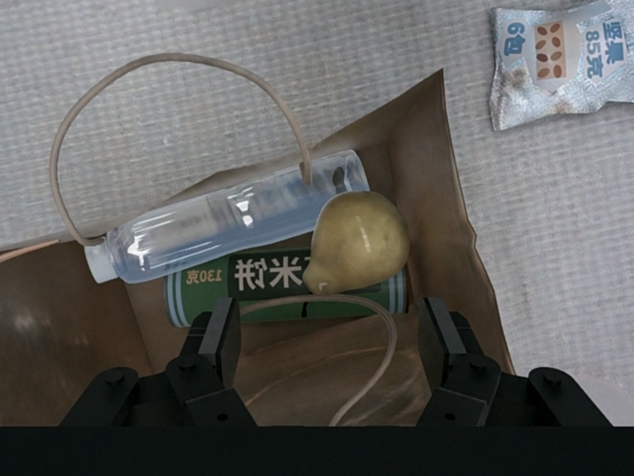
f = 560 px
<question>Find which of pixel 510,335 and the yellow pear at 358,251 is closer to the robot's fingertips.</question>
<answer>The yellow pear at 358,251.</answer>
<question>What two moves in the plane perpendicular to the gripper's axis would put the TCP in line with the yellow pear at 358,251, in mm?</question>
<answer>Right 26 mm, down 62 mm.</answer>
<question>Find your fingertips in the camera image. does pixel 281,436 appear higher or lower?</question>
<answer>Lower.</answer>
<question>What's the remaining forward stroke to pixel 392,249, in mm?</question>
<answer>Approximately 206 mm.</answer>
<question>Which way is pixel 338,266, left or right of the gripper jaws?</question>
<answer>Right.</answer>
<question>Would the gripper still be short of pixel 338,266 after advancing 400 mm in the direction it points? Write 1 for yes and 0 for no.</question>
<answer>0</answer>
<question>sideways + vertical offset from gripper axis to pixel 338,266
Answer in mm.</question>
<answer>Right 12 mm, down 76 mm.</answer>
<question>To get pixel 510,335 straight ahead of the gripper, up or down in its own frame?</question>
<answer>Down.</answer>
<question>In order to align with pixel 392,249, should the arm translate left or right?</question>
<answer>Right.</answer>
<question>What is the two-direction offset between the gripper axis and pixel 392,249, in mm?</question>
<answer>Right 51 mm, down 62 mm.</answer>
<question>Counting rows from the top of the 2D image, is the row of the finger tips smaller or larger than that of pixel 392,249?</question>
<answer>Larger.</answer>
